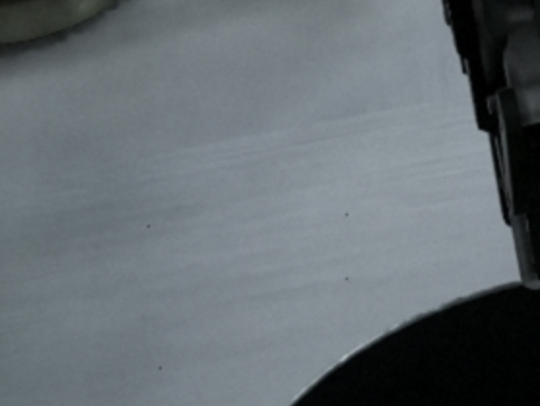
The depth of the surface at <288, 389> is 83.3 centimetres.
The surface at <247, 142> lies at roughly 97.3 centimetres from the camera.
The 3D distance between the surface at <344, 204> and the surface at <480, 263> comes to 7.9 centimetres.
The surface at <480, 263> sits 87.1 centimetres from the camera.
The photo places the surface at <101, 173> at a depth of 97.6 centimetres.
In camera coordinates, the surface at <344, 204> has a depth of 92.1 centimetres.
